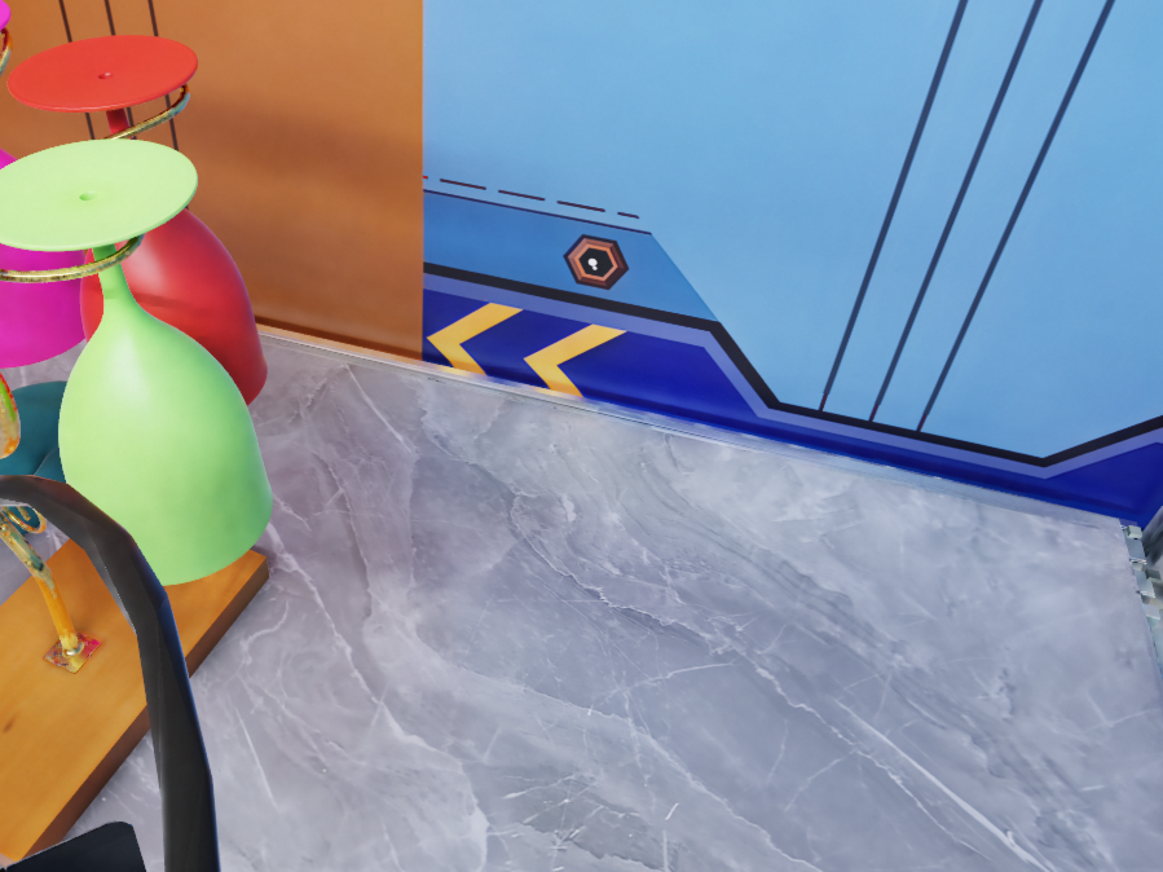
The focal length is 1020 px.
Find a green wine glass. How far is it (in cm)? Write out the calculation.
Pixel: (199, 478)
Edges: (80, 354), (254, 543)
Size in the image = sqrt((254 - 80)^2 + (543 - 354)^2) = 257 px
True size ≈ 11.0 cm
Distance = focal length * true size / size in the image = 1020 * 11.0 / 257 = 43.7 cm
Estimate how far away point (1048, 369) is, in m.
0.70
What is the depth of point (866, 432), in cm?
77.9
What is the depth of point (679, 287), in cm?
74.3
